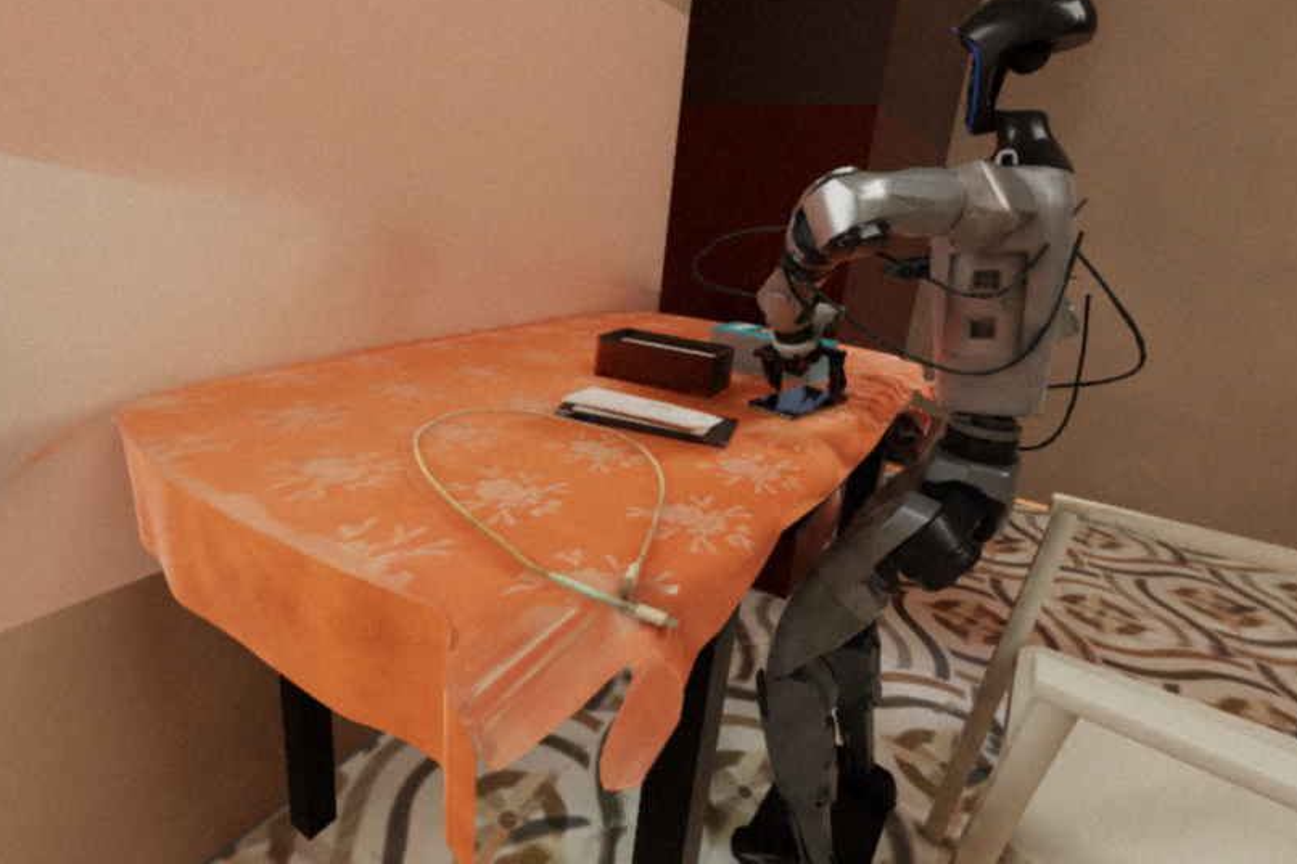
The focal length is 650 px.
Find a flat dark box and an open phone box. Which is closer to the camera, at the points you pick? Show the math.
Flat dark box: at (726, 432), depth ≈ 75.0 cm
Open phone box: at (697, 375), depth ≈ 90.0 cm
Compare the depths: 75.0 < 90.0
Closer: flat dark box
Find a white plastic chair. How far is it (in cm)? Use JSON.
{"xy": [1049, 781], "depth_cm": 72.0}
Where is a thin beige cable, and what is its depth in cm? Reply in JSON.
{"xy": [662, 617], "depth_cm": 40.8}
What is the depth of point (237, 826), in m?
1.033
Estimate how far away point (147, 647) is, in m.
0.851
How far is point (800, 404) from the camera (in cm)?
87.9
